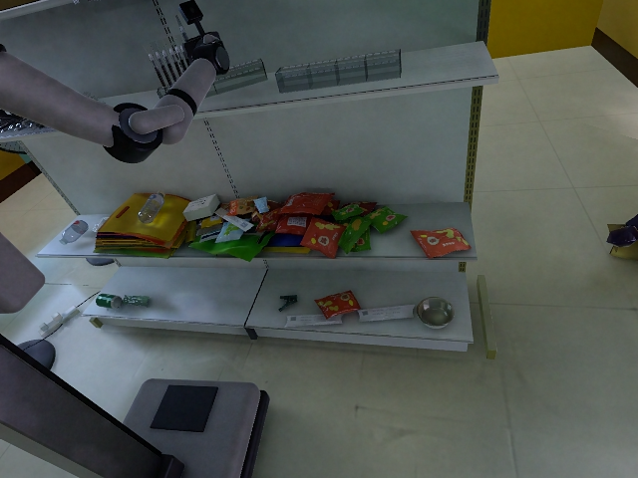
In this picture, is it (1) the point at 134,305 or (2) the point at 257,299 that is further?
(1) the point at 134,305

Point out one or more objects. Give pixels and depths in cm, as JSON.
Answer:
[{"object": "clear holder", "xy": [355, 67], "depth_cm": 85.1}, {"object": "long white packet", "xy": [394, 312], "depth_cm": 142.4}, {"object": "green snack packet", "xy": [361, 226], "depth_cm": 123.5}, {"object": "green carrier bag", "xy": [240, 245], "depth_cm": 131.5}]

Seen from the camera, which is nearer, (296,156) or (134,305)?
(296,156)

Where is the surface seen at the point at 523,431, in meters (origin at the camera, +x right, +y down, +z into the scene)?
(0.653, 0.615, 1.153)

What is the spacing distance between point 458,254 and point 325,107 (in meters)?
0.62

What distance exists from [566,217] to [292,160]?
1422 mm

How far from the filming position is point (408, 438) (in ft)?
3.95

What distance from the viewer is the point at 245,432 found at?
116.1 centimetres

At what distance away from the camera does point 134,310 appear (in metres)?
1.75

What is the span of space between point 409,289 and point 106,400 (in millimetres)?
1372

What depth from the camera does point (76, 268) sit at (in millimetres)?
2309

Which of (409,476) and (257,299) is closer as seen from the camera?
(409,476)

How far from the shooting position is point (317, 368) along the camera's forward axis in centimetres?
145.7

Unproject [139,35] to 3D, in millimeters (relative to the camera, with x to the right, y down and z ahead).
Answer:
(-557, -631, 1119)

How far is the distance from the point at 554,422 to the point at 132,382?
64.16 inches

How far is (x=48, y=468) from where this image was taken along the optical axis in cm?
137.3

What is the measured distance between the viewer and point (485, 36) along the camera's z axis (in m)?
0.94

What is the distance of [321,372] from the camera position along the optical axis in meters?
1.44
